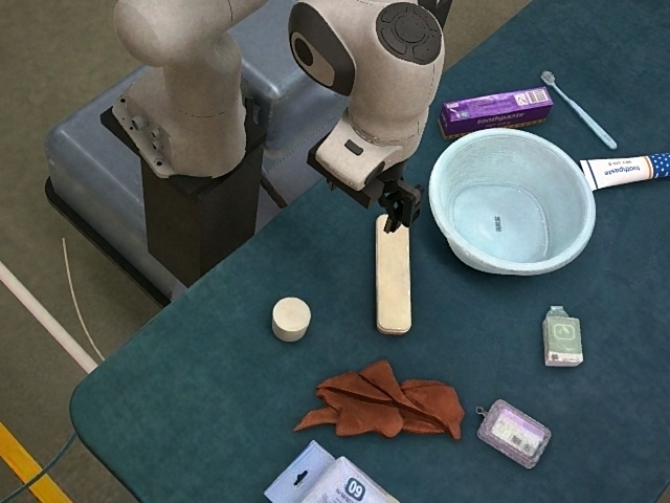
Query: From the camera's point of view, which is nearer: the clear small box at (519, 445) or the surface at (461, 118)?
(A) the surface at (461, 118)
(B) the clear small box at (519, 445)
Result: B
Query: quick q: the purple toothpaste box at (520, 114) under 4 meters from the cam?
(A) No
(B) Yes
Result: B
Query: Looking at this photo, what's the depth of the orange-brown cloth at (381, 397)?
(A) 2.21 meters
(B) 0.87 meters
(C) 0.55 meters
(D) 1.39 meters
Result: D
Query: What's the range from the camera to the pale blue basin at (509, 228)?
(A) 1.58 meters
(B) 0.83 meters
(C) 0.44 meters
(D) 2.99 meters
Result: A
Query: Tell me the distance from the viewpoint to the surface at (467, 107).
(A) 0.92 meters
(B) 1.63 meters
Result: B
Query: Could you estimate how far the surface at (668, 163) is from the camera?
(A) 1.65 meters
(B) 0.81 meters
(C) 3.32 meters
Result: A
